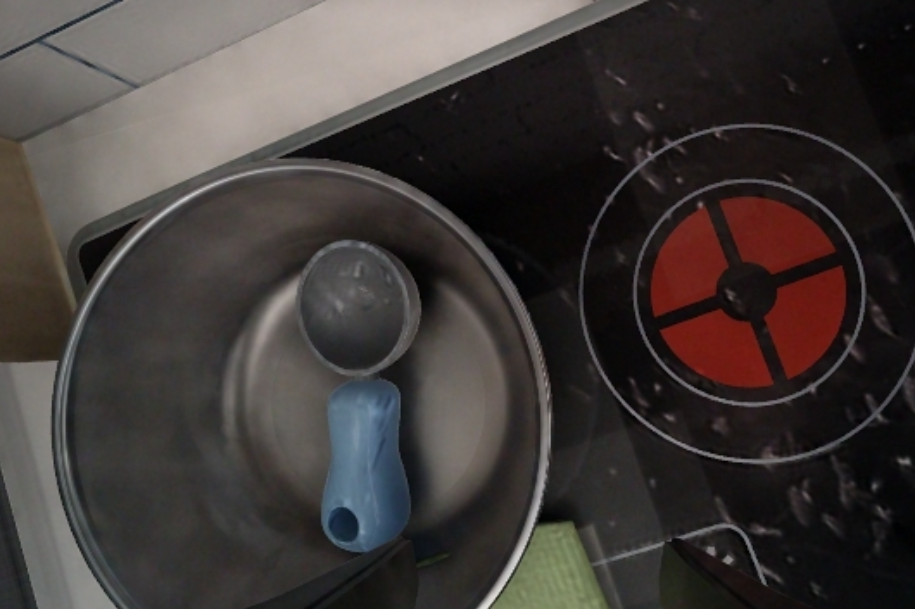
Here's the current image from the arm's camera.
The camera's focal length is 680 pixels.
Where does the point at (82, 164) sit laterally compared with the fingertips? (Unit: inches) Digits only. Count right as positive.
-6.0
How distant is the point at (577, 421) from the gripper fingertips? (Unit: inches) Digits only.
3.1
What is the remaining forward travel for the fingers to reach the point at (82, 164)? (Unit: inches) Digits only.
5.6
